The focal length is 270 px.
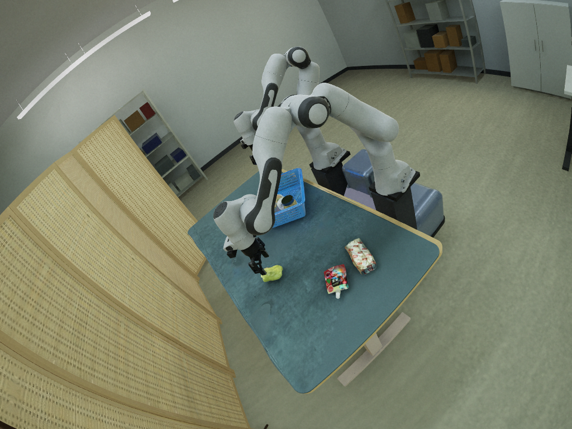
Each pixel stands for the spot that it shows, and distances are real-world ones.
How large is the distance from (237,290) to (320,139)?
91.3 centimetres

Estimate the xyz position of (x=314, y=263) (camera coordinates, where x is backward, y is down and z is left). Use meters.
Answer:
(-1.123, 0.205, -0.121)

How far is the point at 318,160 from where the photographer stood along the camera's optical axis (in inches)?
60.72

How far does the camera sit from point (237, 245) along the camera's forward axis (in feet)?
3.184

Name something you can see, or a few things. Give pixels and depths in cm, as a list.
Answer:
- yellow pouch [273, 275]: 111.3 cm
- blue basket [302, 213]: 134.2 cm

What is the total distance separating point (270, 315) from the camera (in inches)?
40.48

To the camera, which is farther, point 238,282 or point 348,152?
point 348,152

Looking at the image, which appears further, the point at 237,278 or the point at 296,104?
the point at 237,278

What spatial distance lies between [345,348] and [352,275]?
0.954 feet

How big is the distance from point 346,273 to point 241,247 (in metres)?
0.400

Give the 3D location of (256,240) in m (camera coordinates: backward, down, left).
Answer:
(-1.021, 0.098, 0.111)

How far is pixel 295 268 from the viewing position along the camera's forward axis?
3.775ft

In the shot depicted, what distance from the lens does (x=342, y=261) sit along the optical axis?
1.065 meters

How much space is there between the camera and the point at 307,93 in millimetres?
1302

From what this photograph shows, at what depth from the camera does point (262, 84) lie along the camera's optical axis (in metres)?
1.276

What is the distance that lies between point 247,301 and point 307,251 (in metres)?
0.347

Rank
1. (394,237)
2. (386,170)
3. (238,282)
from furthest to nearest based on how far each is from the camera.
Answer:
(238,282) > (386,170) > (394,237)

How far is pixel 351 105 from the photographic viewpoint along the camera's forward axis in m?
0.886
